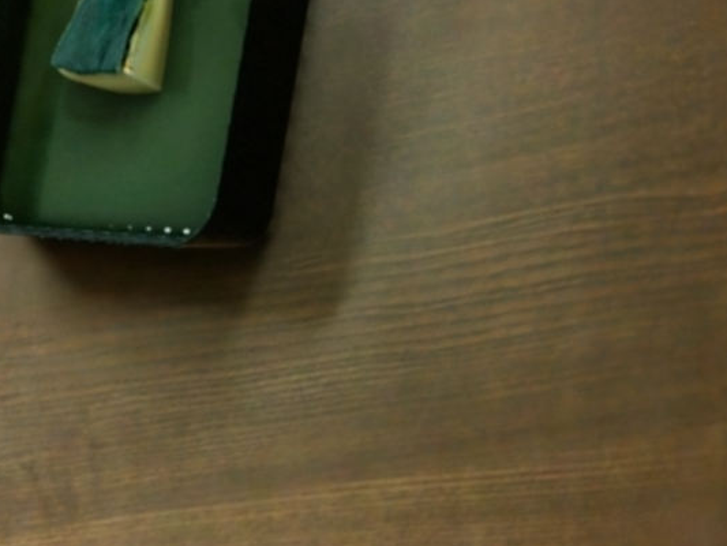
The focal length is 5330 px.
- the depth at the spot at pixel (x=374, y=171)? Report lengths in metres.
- 2.29 m
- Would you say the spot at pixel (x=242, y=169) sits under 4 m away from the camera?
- yes
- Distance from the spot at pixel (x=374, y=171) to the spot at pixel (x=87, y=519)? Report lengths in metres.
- 0.21 m
